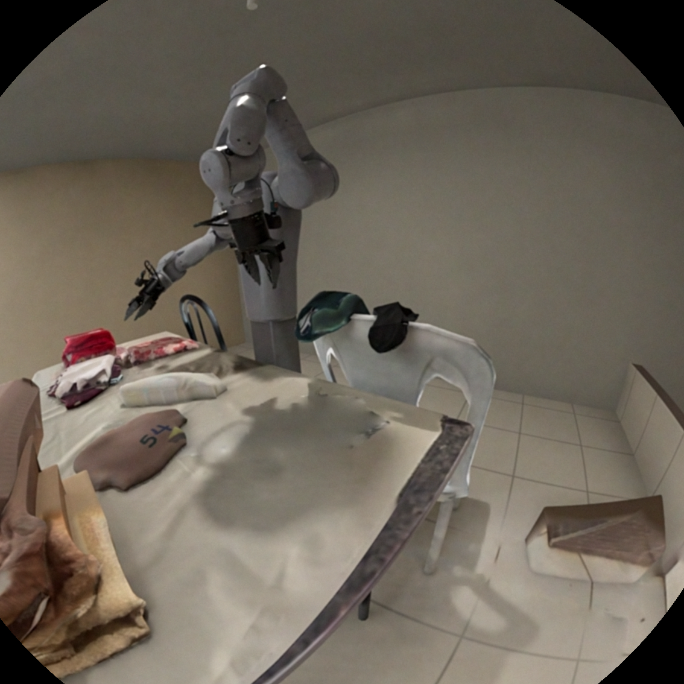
Relative to the camera, the light tan folded towel near <86, 511> sits at a depth of 19.5 centimeters.
Relative to the camera, pixel <211, 415> sits at a depth of 51.7 centimeters.
Relative to the camera, the white rolled garment near <156, 387> sits at a depth of 55.0 centimeters.
Relative to the camera, the brown folded cloth near <31, 471> sits at a depth of 14.0 centimeters.
Relative to the camera, pixel <297, 622> sits at a depth of 15.9 centimeters.
Relative to the camera, the tan-brown folded cloth near <59, 531> sits at a depth of 11.4 centimeters.
